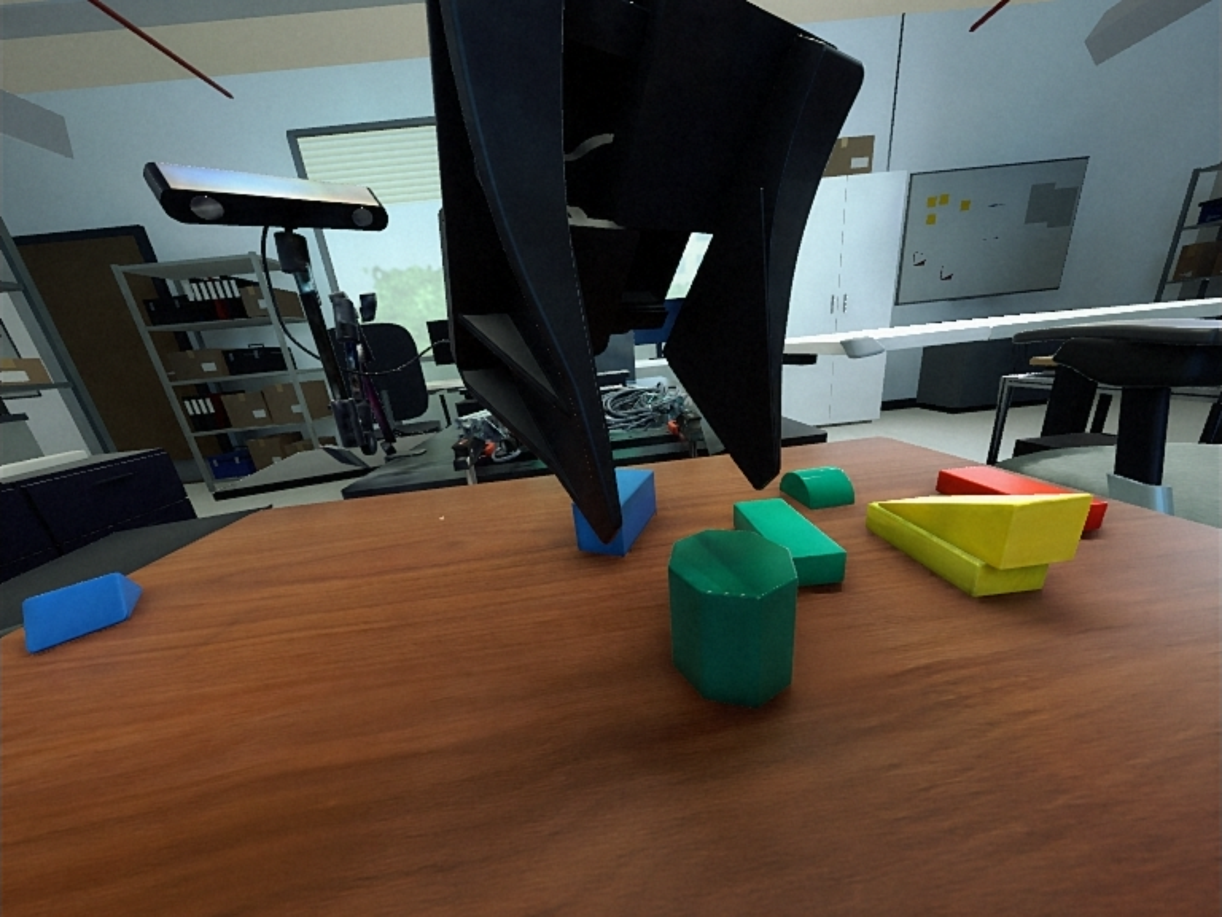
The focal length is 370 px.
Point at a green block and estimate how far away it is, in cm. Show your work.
Location: (734, 632)
Edges: (669, 614), (795, 622)
Apparent span = √((795 - 669)² + (622 - 614)²) = 126 px
Physical span ≈ 3.7 cm
Distance from the camera = focal length · physical span / apparent span = 370 · 3.7 / 126 = 10.9 cm
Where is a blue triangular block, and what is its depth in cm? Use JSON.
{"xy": [91, 604], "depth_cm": 18.4}
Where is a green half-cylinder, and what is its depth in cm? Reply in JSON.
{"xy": [826, 494], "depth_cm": 22.9}
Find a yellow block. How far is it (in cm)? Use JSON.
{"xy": [977, 578], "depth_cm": 14.3}
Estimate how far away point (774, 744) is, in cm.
10.1
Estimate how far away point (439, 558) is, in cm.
21.8
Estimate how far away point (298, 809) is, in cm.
9.7
